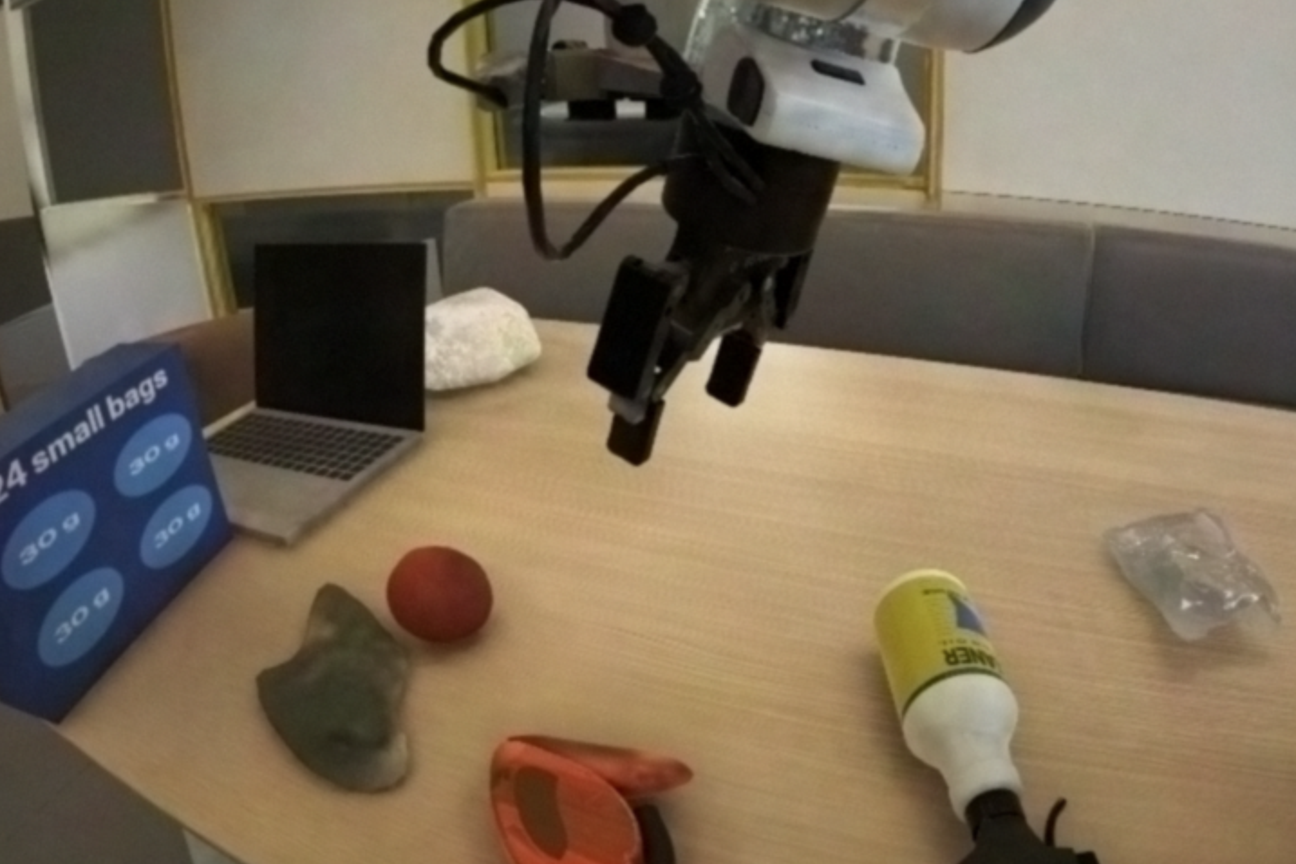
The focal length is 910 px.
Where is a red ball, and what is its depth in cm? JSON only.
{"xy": [441, 588], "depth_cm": 60.3}
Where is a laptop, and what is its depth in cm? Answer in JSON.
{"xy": [315, 308], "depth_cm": 96.1}
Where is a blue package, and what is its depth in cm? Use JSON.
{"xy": [111, 481], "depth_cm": 59.5}
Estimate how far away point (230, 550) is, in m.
0.747
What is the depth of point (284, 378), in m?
0.993
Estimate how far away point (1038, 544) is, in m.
0.741
